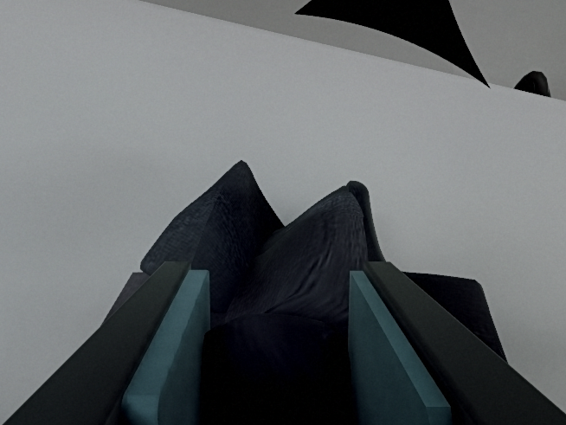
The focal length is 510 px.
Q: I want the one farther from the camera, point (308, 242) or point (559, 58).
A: Point (559, 58)
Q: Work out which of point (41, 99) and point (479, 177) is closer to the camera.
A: Point (41, 99)
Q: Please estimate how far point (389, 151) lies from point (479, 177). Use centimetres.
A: 4.9 centimetres
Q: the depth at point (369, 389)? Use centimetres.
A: 6.5 centimetres
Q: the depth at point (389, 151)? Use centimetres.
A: 25.7 centimetres
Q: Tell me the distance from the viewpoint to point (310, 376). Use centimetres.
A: 7.4 centimetres
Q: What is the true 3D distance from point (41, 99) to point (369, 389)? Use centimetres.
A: 20.6 centimetres
